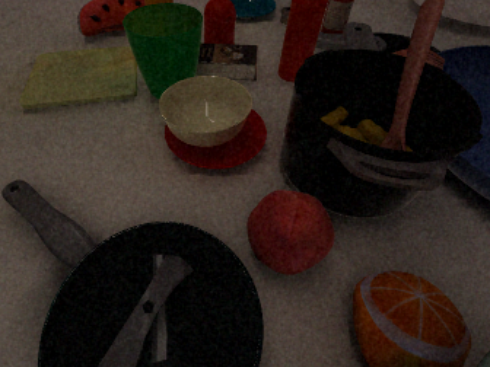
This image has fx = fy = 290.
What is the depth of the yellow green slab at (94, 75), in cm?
32.6
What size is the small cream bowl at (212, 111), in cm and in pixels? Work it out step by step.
True size: about 7.9 cm
Opposite edges: (159, 111), (250, 111)
Size in the image = 250 - 159 = 91 px
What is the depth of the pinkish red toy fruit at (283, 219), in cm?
16.9
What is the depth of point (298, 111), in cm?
19.5
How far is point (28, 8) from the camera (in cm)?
50.2
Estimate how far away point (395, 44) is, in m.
0.37
